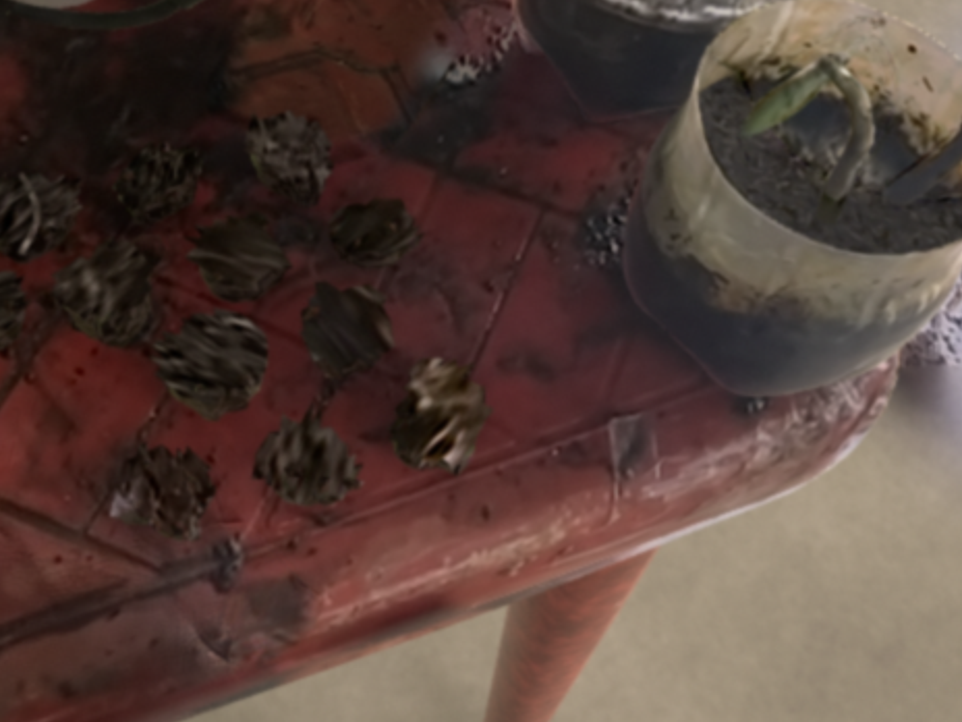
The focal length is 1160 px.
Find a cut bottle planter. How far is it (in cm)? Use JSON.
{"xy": [761, 200], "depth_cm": 37.0}
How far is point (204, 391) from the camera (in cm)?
37.3
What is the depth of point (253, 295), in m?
0.412
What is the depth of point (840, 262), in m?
0.328
